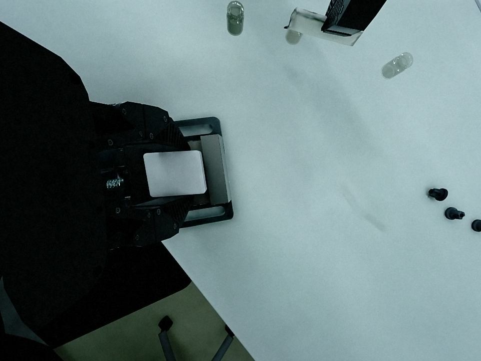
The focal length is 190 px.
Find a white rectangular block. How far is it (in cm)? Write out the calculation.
Location: (159, 165)
Endpoints: (146, 175), (203, 171)
Size in the image = √((203 − 146)² + (175 − 171)²) = 57 px
Actual size ≈ 5.5 cm
Distance = focal length × actual size ÷ size in the image = 190 × 5.5 ÷ 57 = 18.3 cm
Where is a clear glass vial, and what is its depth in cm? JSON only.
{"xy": [397, 68], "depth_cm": 24.8}
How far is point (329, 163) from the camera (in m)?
0.269
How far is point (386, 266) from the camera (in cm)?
28.5
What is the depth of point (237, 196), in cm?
25.9
